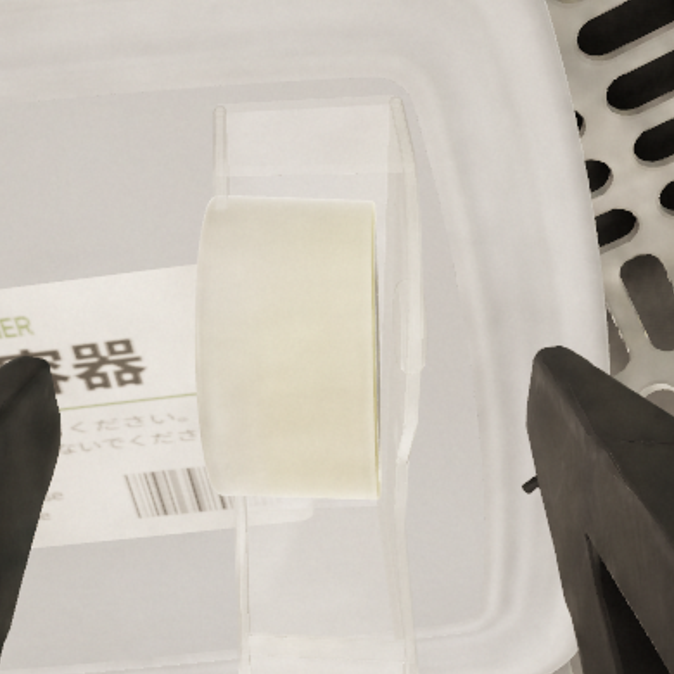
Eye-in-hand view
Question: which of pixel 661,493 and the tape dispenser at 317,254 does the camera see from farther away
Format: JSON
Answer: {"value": "tape dispenser at 317,254"}

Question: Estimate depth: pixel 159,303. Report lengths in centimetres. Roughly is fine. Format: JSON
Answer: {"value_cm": 19}

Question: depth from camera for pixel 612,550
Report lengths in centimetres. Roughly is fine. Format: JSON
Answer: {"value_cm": 13}

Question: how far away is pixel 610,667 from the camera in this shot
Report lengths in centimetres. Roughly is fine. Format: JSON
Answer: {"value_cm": 13}

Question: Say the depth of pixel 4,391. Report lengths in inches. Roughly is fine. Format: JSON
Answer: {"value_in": 5}

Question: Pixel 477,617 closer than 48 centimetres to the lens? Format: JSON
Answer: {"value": true}

